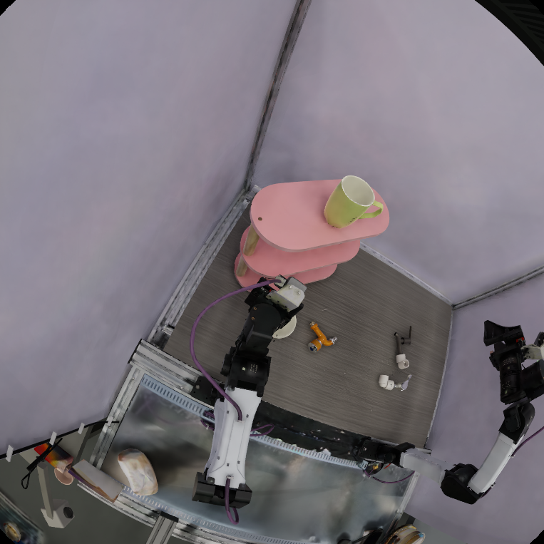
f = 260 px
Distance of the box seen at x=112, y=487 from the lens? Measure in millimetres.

467

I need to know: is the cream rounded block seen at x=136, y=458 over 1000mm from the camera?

no

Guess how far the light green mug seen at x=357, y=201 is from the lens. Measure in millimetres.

564

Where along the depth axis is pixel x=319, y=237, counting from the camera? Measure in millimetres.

569

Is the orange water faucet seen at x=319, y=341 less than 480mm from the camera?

no

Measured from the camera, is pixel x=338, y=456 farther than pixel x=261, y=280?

yes

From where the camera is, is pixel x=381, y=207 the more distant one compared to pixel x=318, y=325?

no

